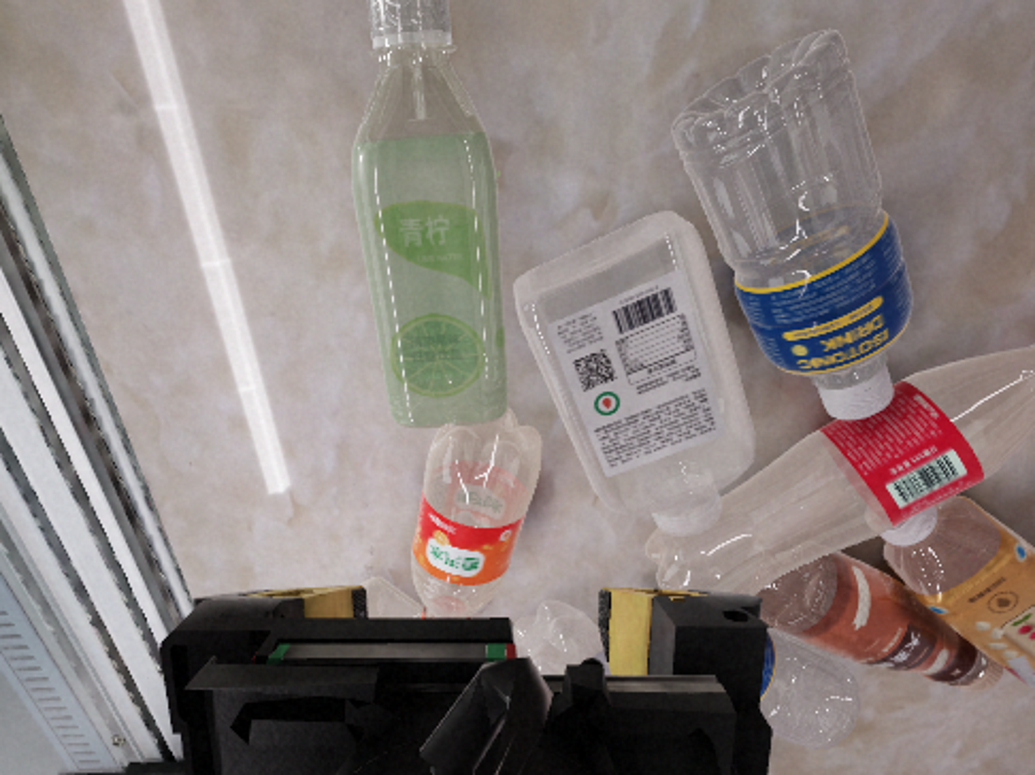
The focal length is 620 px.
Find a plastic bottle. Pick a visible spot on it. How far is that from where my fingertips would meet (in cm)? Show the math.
Where the fingertips would meet: pixel (483, 605), depth: about 21.1 cm
Plastic bottle: pixel (456, 512), depth: about 30.6 cm
Ahead = object depth - fingertip depth = 30.6 - 21.1 = 9.5 cm
Right of the fingertips: about -1.4 cm
Down from the fingertips: about -2.5 cm
Distance = sqrt(ahead^2 + right^2 + down^2) = sqrt(9.5^2 + (-1.4)^2 + (-2.5)^2) = 9.9 cm
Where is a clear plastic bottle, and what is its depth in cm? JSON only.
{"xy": [654, 316], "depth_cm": 26.1}
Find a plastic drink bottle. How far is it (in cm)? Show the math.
Position in the image: (835, 256)
Edges: (749, 63), (859, 393)
Size in pixels = sqrt((859 - 749)^2 + (393 - 63)^2) = 348 px
Actual size: about 14.8 cm
Distance = focal length * actual size / size in pixels = 620 * 14.8 / 348 = 26.4 cm
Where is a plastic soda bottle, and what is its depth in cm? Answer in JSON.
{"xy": [795, 526], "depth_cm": 31.5}
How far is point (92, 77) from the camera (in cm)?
26.0
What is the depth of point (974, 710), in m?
0.48
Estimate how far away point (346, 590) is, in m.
0.18
